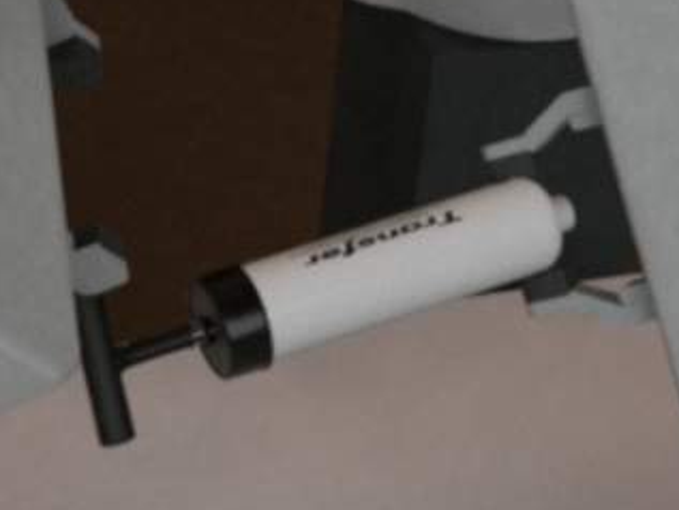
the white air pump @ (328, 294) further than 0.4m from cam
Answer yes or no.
Yes.
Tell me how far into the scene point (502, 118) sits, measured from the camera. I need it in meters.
1.273m.
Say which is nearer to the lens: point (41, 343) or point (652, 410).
Point (41, 343).
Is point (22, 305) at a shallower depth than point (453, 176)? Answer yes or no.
Yes.
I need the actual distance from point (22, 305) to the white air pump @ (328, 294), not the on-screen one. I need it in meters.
0.171m.
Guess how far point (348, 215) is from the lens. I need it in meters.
1.398m.
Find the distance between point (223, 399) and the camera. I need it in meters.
1.076m.
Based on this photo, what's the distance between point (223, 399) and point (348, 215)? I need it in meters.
0.340m.
